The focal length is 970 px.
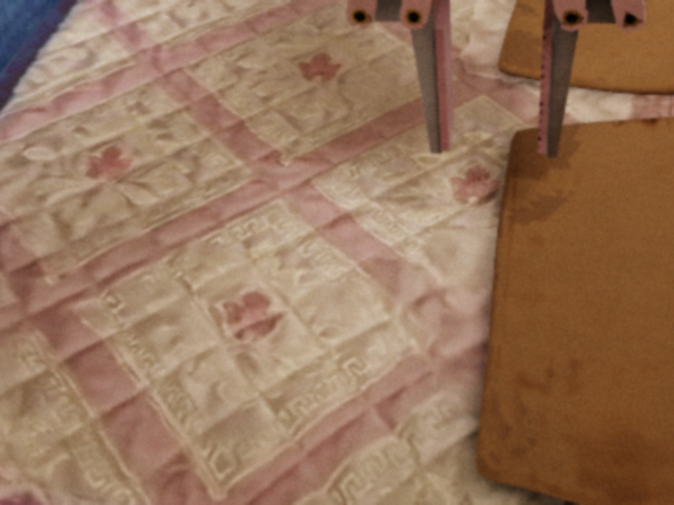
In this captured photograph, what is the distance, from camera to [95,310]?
0.398 m

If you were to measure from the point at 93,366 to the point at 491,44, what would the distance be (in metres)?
0.273

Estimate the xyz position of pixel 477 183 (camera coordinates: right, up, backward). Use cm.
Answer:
(6.3, 3.1, -43.5)

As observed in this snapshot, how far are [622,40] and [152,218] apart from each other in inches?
9.80

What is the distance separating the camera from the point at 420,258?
40.3 cm

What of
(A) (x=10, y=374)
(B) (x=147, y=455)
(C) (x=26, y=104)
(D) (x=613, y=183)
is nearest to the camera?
(B) (x=147, y=455)

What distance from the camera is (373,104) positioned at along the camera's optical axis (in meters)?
0.486

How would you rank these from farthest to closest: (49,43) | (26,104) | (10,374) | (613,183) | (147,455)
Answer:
1. (49,43)
2. (26,104)
3. (613,183)
4. (10,374)
5. (147,455)

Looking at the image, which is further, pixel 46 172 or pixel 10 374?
pixel 46 172

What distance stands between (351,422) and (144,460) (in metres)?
0.076

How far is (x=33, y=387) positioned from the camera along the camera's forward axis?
0.373 meters

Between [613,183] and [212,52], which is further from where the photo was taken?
[212,52]

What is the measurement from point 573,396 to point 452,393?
4.4 cm

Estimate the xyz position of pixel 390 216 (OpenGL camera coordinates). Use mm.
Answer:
(23, 15, -423)

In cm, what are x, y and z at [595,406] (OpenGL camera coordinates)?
(9.0, -5.3, -33.5)

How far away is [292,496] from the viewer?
0.339m

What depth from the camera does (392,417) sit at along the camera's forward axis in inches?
13.77

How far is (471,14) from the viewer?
54.1 centimetres

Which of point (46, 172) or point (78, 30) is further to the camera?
point (78, 30)

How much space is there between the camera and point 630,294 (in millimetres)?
367

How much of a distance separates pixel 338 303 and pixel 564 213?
10.2 centimetres

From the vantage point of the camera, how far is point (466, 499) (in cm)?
33.0

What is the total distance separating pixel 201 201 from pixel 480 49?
177 mm
